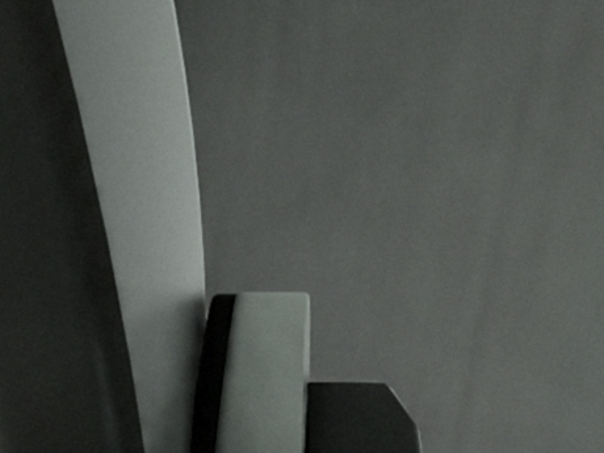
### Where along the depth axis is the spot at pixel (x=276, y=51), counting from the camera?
around 164 mm

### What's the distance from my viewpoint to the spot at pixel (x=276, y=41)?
around 163 mm

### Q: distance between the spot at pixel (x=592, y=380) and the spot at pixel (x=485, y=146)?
around 30 mm

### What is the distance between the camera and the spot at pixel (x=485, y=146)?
around 157 mm

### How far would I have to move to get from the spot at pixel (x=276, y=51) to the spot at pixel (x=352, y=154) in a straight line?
around 15 mm

